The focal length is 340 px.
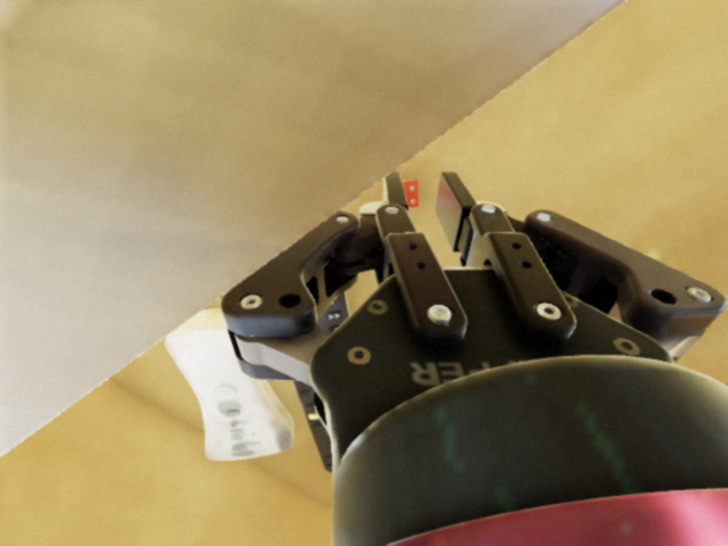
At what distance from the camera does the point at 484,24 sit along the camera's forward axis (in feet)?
0.060

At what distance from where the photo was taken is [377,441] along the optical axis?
0.050 metres

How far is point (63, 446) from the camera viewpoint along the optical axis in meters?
0.206

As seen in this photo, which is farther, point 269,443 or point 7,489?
point 269,443

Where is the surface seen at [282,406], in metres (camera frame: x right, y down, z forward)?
(-0.065, 0.107, 0.276)

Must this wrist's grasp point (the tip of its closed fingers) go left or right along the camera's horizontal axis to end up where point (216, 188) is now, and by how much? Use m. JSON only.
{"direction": "left", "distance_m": 0.035}

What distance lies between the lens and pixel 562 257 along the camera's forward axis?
12.5 cm

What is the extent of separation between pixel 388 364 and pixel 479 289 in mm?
37

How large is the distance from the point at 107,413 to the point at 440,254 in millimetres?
252

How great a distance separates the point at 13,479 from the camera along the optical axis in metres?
0.181

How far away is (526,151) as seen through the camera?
196 millimetres

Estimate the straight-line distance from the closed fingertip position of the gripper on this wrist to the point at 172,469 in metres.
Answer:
0.263

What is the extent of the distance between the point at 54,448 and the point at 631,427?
0.281 metres

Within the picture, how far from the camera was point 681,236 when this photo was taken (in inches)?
9.24

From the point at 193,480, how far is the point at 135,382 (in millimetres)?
87

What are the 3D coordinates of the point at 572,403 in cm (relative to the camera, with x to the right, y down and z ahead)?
(2.4, 1.5, 4.0)

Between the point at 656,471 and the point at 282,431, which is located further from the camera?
the point at 282,431

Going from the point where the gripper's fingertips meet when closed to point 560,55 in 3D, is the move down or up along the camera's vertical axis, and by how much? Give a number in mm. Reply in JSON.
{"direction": "up", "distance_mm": 69}

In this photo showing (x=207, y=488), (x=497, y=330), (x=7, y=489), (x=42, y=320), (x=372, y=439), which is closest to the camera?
(x=42, y=320)

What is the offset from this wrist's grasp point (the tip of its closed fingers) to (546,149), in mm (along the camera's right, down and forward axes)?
(78, -30, 27)

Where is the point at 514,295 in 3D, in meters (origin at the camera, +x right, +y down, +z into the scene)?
(0.038, 0.006, 0.085)

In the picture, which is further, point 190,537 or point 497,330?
point 190,537

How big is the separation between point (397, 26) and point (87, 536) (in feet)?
0.934

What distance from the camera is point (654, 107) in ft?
0.623

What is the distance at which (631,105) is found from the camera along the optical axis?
18.8cm

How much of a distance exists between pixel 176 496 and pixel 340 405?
25.6cm

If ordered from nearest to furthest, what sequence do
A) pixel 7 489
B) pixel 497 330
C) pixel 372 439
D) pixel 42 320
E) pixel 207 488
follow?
pixel 42 320 → pixel 372 439 → pixel 497 330 → pixel 7 489 → pixel 207 488
